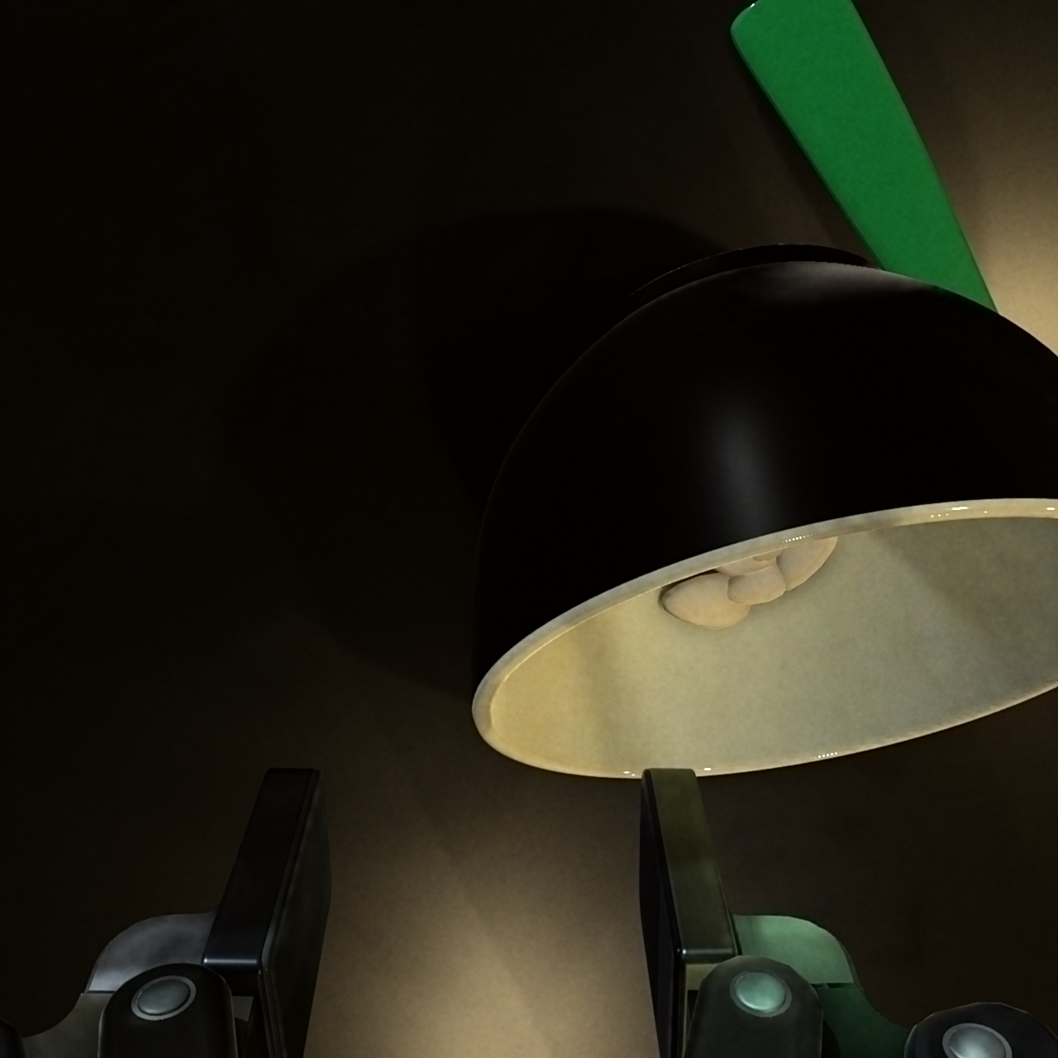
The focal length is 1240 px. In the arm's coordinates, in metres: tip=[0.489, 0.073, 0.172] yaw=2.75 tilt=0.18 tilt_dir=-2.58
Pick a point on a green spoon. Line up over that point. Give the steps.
Green spoon: at (820, 52)
Going straight down, the gripper lands at: (450, 603)
Error right in the image ≈ 0.070 m
Error up in the image ≈ 0.107 m
Image right, in the arm's axes = (cos(yaw), sin(yaw)) = (cos(2.75), sin(2.75)) = (-0.924, 0.382)
Image up, in the arm's axes = (-sin(yaw), cos(yaw)) = (-0.382, -0.924)
Move = error right * image right + error up * image up = 0.070 * (-0.924, 0.382) + 0.107 * (-0.382, -0.924) = (-0.106, -0.072) m
New position = tip + move = (0.489, 0.073) + (-0.106, -0.072) = (0.383, 0.001) m
Distance to move = sqrt((-0.106)^2 + (-0.072)^2) = 0.128 m
Lined up before moving (within 0.02 m)? 0.128 >= 0.02, so no
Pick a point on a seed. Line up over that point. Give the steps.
Seed: at (695, 604)
Going straight down, the gripper lands at: (450, 603)
Error right in the image ≈ 0.049 m
Error up in the image ≈ 0.003 m
Image right, in the arm's axes = (cos(yaw), sin(yaw)) = (cos(2.75), sin(2.75)) = (-0.924, 0.382)
Image up, in the arm's axes = (-sin(yaw), cos(yaw)) = (-0.382, -0.924)
Move = error right * image right + error up * image up = 0.049 * (-0.924, 0.382) + 0.003 * (-0.382, -0.924) = (-0.046, 0.016) m
New position = tip + move = (0.489, 0.073) + (-0.046, 0.016) = (0.443, 0.089) m
Distance to move = sqrt((-0.046)^2 + 0.016^2) = 0.049 m
Lined up before moving (within 0.02 m)? 0.049 >= 0.02, so no
